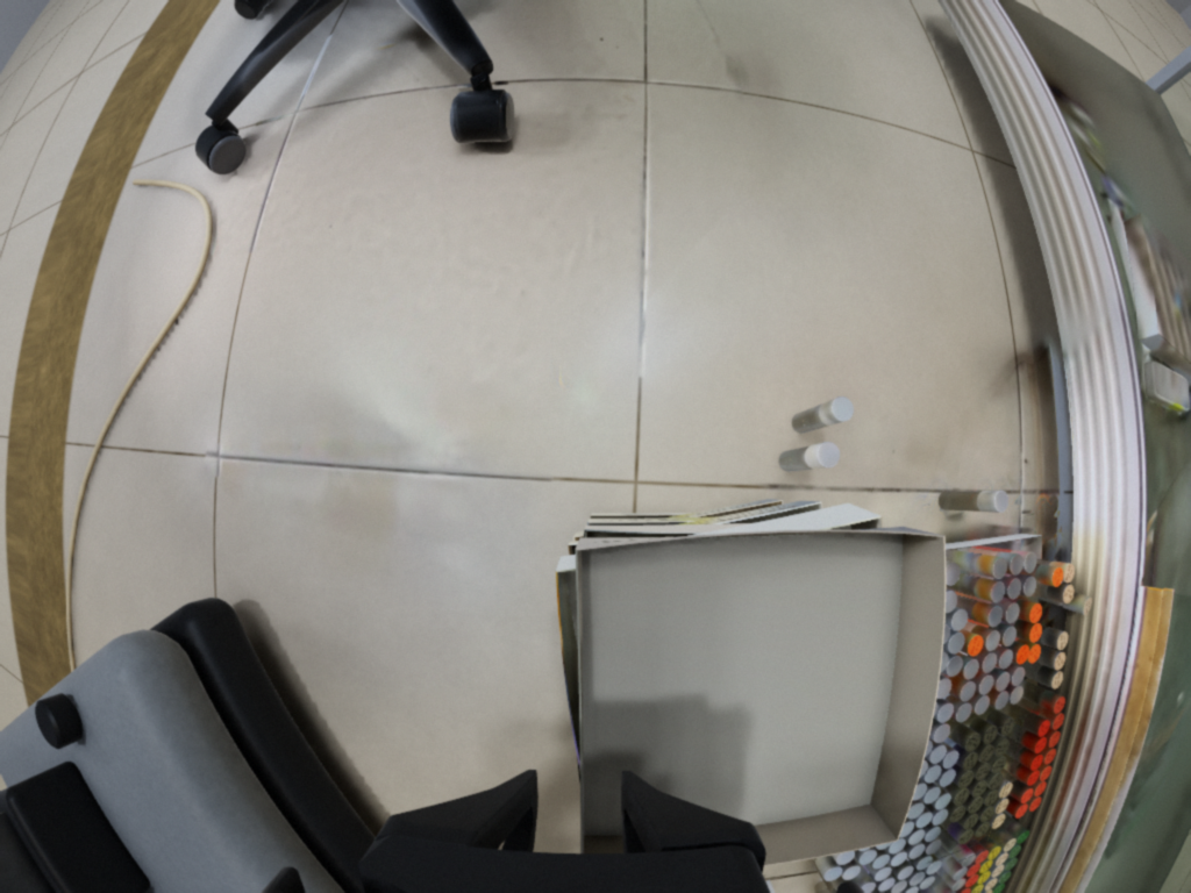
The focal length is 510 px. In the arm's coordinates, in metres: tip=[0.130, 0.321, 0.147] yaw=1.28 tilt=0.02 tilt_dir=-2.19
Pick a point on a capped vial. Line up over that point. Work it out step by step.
Capped vial: pixel (822, 418)
Where the gripper would land: (585, 718)
Offset right in the image ≈ 0.165 m
Offset up in the image ≈ 0.147 m
Image right, in the arm's axes = (cos(yaw), sin(yaw)) = (cos(1.28), sin(1.28)) = (0.287, 0.958)
Image up, in the arm's axes = (-sin(yaw), cos(yaw)) = (-0.958, 0.287)
Move = offset right × image right + offset up × image up = 0.165 × (0.287, 0.958) + 0.147 × (-0.958, 0.287) = (-0.093, 0.200) m
Target = tip + move = (0.130, 0.321) + (-0.093, 0.200) = (0.037, 0.521) m
Length of the move = √((-0.093)² + 0.200²) = 0.221 m
Lined up before moving (within 0.02 m)? 0.221 ≥ 0.02, so no
